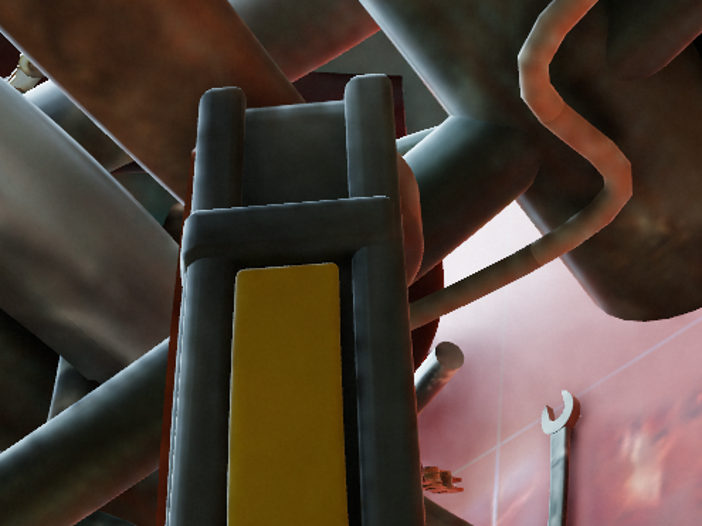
(1) Please tell me the depth of the spot at pixel [64, 440] as seen from the camera.
A) 410 millimeters
B) 737 millimeters
C) 228 millimeters
D) 1328 millimeters
Solution: C
(2) The spot at pixel [183, 141] from the spot at pixel [64, 440], distance?
A) 122 millimeters
B) 203 millimeters
Solution: A
(3) Okay, the spot at pixel [118, 437] versus the spot at pixel [183, 141]: which one's closer to the camera?
A) the spot at pixel [183, 141]
B) the spot at pixel [118, 437]
Solution: A
(4) Distance of the spot at pixel [214, 56] from the lens?
A) 55 millimeters
B) 27 millimeters
C) 113 millimeters
Solution: C
(5) Determine the additional camera distance of the spot at pixel [592, 375] over the spot at pixel [610, 274].
A) 653 millimeters
B) 1159 millimeters
C) 368 millimeters
Solution: A
(6) If I drew a straight line from the spot at pixel [610, 274] to the spot at pixel [112, 247], how long would it be?
A) 49 millimeters
B) 23 millimeters
C) 101 millimeters
D) 210 millimeters
Solution: C
